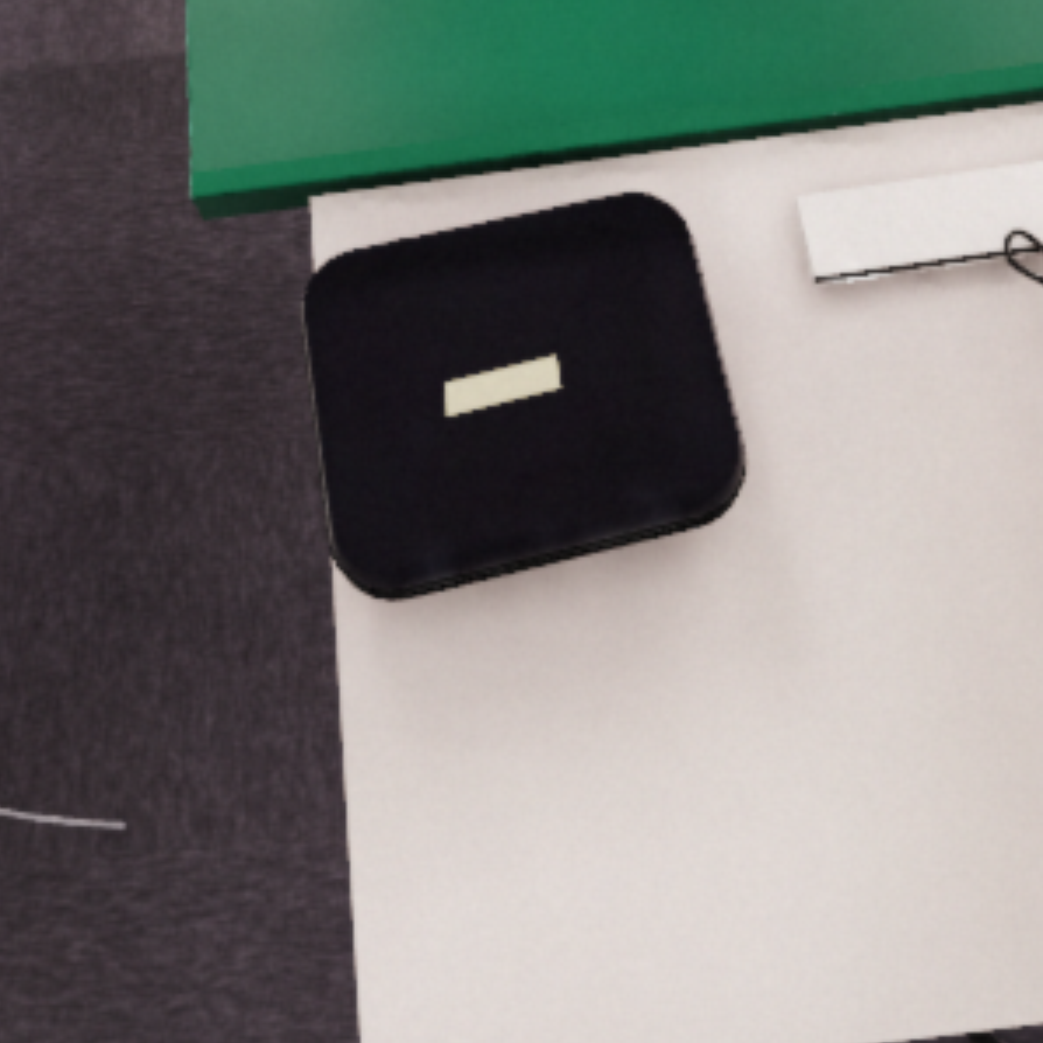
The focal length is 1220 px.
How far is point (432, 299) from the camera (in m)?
0.816
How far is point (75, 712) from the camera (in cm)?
154.5
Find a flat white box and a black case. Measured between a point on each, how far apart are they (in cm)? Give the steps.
Flat white box: at (950, 236), depth: about 89.6 cm
Black case: at (544, 453), depth: about 77.2 cm
Gap in the image plane: about 33.9 cm
Depth gap = 89.6 - 77.2 = 12.4 cm
Straight-line distance = sqrt(gap in the image plane^2 + depth gap^2) = sqrt(33.9^2 + 12.4^2) = 36.1 cm
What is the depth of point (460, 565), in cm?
76.4
